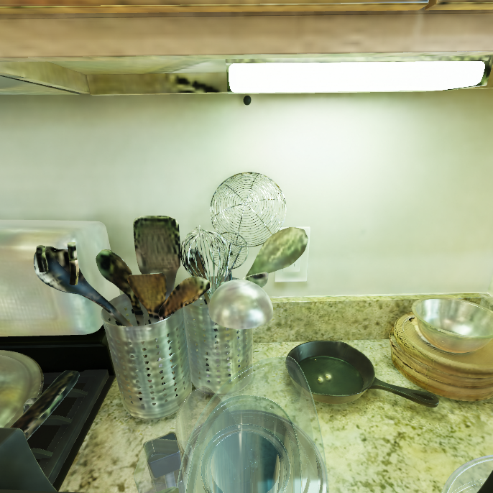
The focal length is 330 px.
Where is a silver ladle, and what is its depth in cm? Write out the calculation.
Location: (231, 304)
Edge pixels: (209, 306), (271, 302)
Span in pixels = sqrt((271 - 209)**2 + (306 - 302)**2) = 62 px
Real span ~ 8.2 cm
Depth = focal length * real span / span in pixels = 330 * 8.2 / 62 = 43.6 cm
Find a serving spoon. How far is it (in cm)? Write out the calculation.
Location: (284, 247)
Edge pixels: (264, 242), (288, 266)
Span in pixels = sqrt((288 - 264)**2 + (266 - 242)**2) = 34 px
Real span ~ 5.2 cm
Depth = focal length * real span / span in pixels = 330 * 5.2 / 34 = 50.5 cm
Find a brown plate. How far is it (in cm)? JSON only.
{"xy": [432, 382], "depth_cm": 56.5}
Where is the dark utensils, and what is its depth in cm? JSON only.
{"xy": [54, 261], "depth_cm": 43.8}
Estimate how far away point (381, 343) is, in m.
0.72
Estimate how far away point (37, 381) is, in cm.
48.0
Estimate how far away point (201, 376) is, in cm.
57.4
